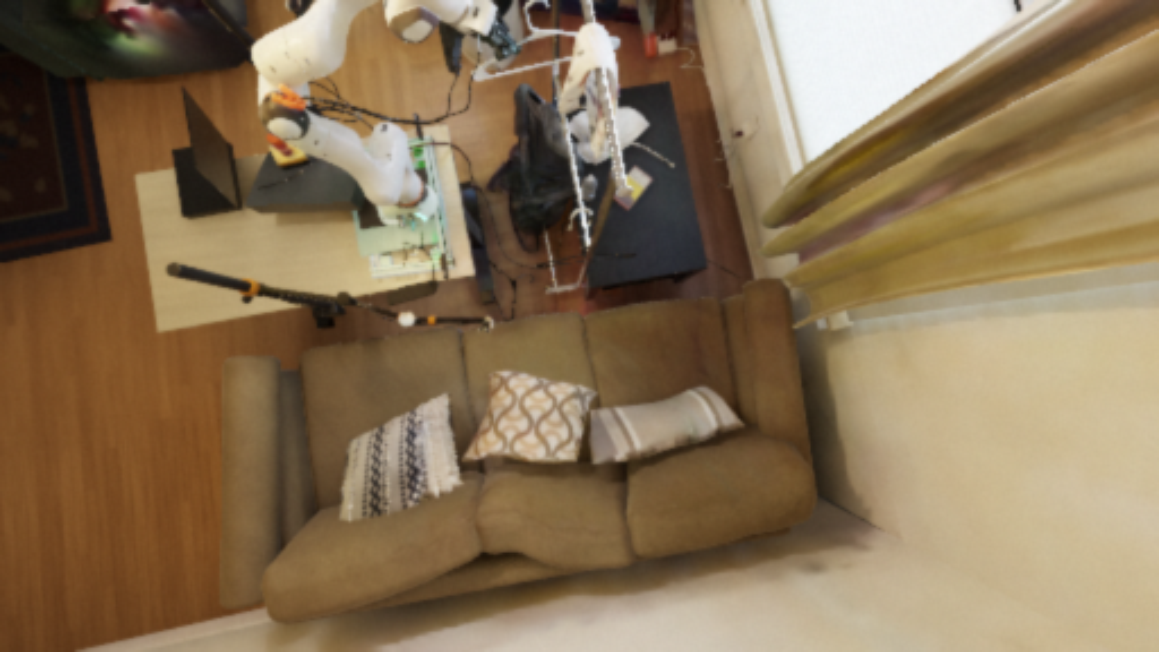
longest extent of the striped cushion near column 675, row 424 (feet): 2
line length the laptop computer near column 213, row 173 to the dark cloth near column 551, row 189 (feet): 4
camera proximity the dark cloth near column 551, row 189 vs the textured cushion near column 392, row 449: textured cushion
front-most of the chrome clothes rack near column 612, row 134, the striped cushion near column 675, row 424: chrome clothes rack
